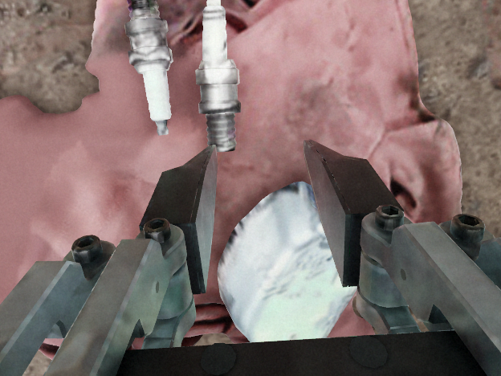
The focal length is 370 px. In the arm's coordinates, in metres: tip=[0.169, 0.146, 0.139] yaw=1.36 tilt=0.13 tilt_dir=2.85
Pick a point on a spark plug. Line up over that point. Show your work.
Spark plug: pixel (148, 62)
Where the gripper would land: (254, 117)
Gap right in the image ≈ -0.048 m
Gap up in the image ≈ 0.034 m
Image right, in the arm's axes = (cos(yaw), sin(yaw)) = (cos(1.36), sin(1.36)) = (0.209, 0.978)
Image up, in the arm's axes = (-sin(yaw), cos(yaw)) = (-0.978, 0.209)
Move = gap right * image right + gap up * image up = -0.048 * (0.209, 0.978) + 0.034 * (-0.978, 0.209) = (-0.043, -0.040) m
Target = tip + move = (0.169, 0.146) + (-0.043, -0.040) = (0.126, 0.106) m
Distance to move = sqrt((-0.043)^2 + (-0.040)^2) = 0.059 m
Lined up before the move (within 0.02 m)? 0.059 >= 0.02, so no
